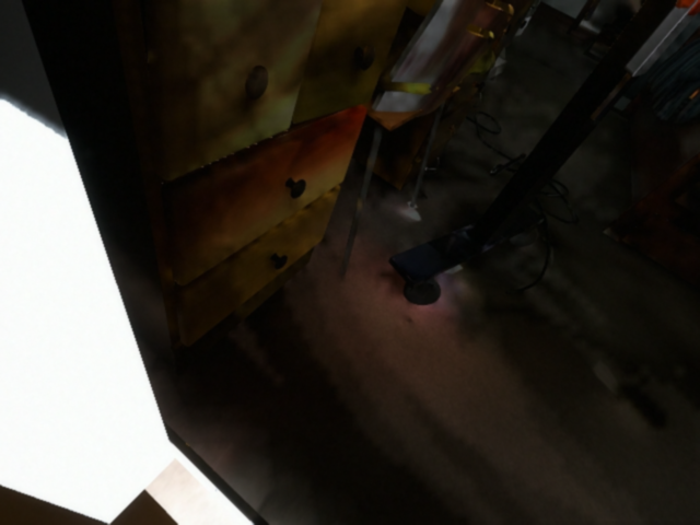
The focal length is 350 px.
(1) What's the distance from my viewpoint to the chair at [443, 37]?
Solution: 0.528 m or so.
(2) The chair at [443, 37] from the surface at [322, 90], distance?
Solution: About 0.243 m.
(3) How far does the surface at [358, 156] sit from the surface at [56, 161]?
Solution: Estimated: 1.127 m.
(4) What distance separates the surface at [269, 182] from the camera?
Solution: The camera is 0.431 m from the surface at [269, 182].
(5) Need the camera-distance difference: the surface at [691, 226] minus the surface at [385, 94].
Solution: By about 0.700 m.
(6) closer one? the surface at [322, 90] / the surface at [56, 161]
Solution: That's the surface at [56, 161].
